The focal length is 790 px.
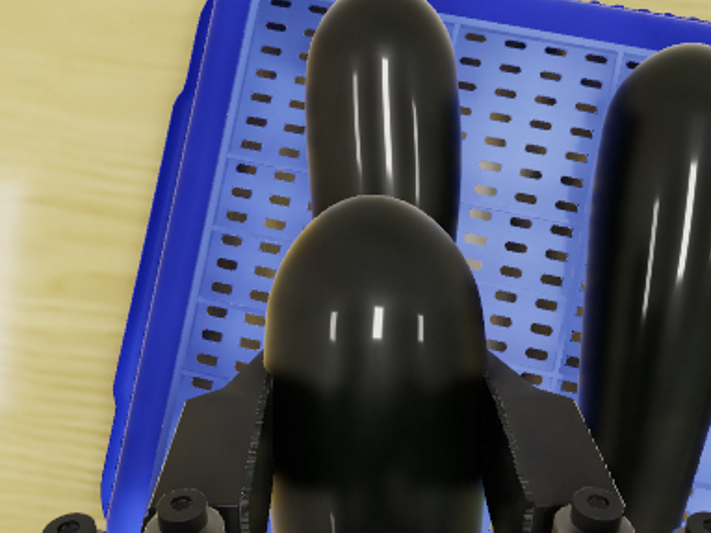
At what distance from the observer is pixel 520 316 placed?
0.231 meters

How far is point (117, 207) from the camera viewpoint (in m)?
0.347

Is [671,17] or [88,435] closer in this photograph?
[671,17]

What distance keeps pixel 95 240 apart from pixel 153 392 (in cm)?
13.1

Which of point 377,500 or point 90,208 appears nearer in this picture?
point 377,500

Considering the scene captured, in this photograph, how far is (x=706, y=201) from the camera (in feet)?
0.609

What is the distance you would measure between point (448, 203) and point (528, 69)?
61mm

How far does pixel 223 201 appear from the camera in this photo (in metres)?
0.239

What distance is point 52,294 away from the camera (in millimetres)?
349

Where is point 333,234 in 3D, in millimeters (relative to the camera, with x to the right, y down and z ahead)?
(-4, -5, 135)

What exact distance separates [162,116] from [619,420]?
0.237 metres

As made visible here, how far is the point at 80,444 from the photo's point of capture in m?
0.346

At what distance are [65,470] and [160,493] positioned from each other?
10.49 inches

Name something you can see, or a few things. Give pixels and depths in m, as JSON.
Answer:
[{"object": "dark purple eggplant", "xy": [385, 307], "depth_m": 0.129}]

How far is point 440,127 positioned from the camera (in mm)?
194

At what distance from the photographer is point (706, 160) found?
18.6cm

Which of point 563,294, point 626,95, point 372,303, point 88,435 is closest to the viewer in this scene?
point 372,303

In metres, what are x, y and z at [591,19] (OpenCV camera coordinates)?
(0.069, -0.073, 0.233)
